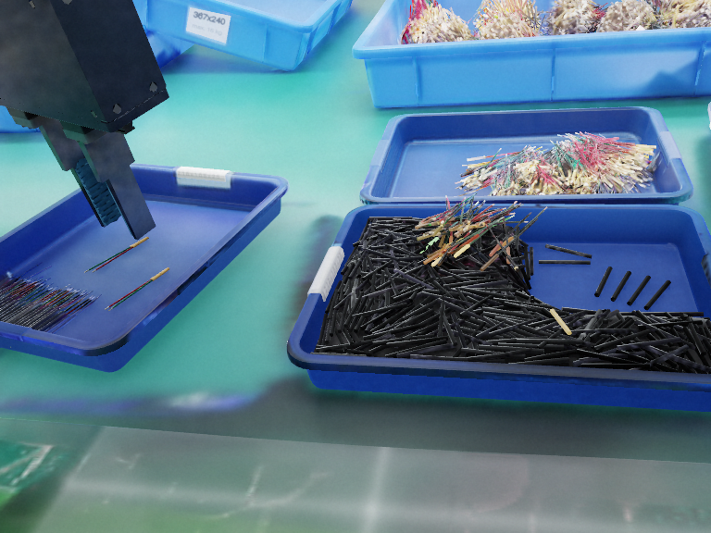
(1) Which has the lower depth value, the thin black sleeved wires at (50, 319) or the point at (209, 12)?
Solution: thin black sleeved wires at (50, 319)
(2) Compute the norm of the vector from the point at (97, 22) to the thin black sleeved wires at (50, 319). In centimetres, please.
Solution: 18.3
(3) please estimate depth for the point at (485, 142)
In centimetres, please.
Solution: 60.7
